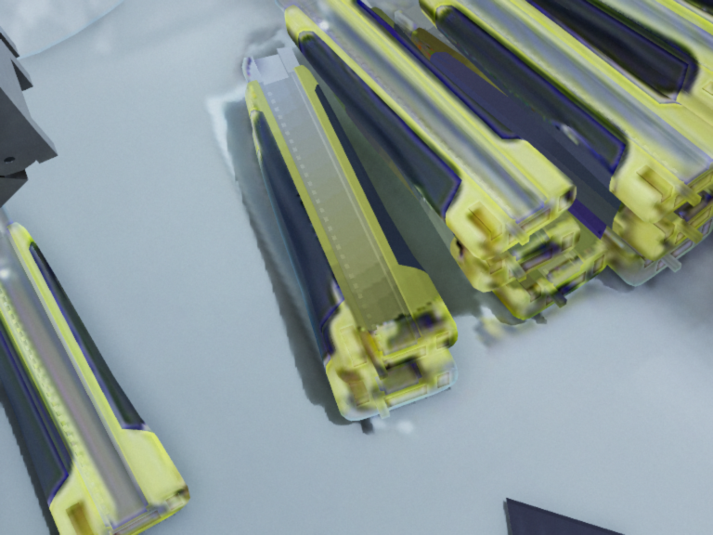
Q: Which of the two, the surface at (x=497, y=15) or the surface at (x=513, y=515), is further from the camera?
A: The surface at (x=497, y=15).
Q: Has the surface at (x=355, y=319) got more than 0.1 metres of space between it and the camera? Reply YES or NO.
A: YES.
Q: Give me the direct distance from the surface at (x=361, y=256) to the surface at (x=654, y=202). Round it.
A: ~0.09 metres.
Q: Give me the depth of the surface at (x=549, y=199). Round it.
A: ~0.35 metres.
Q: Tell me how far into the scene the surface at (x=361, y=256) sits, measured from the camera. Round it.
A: ~0.37 metres.
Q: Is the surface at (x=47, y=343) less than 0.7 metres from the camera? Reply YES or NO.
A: YES.
